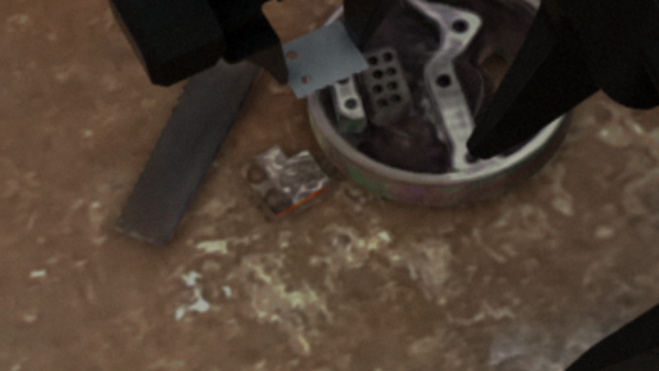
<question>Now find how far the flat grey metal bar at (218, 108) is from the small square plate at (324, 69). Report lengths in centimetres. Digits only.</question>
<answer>7.9</answer>
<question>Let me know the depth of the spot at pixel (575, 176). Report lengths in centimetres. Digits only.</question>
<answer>89.3</answer>
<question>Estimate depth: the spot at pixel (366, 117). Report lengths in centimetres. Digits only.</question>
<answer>90.0</answer>
